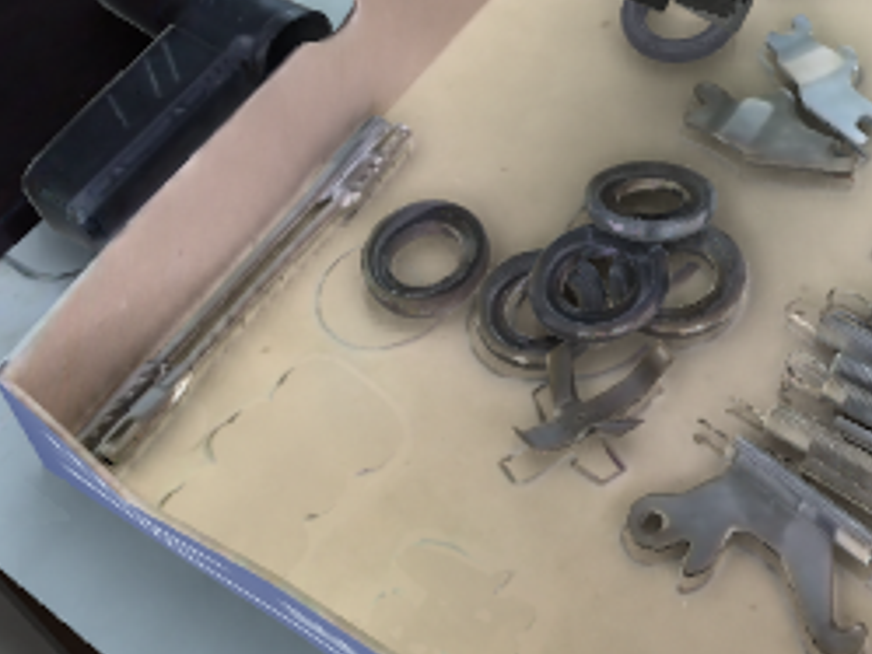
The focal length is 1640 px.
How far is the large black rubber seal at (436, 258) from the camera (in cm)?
56.8
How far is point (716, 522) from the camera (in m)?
0.49
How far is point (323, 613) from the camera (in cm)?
43.7
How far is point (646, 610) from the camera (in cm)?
47.9
